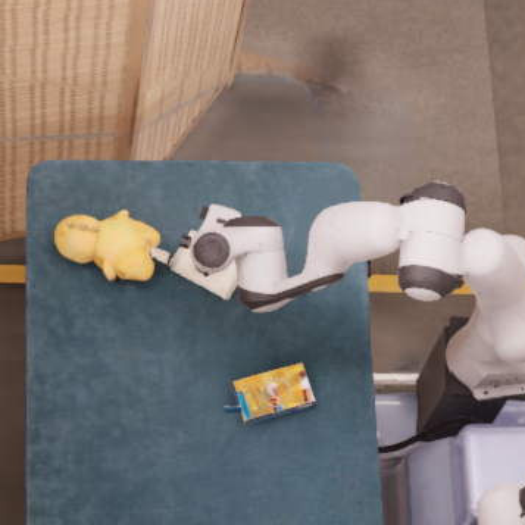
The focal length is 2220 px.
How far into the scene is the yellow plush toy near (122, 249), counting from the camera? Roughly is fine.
Around 15 feet.
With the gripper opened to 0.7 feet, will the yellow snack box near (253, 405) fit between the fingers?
Yes.
